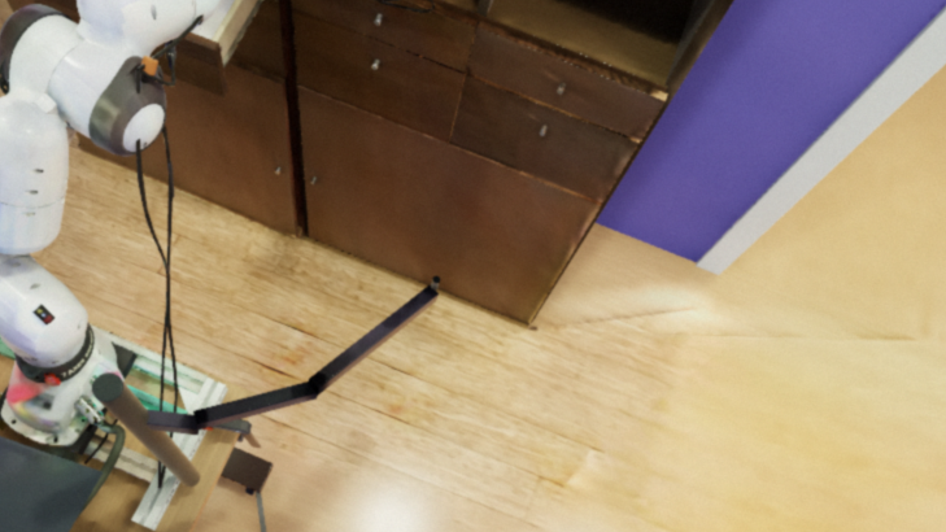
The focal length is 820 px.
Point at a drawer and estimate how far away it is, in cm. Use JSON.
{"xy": [571, 90], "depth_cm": 146.3}
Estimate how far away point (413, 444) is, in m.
2.287
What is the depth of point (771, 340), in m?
2.488
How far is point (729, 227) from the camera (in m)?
2.325
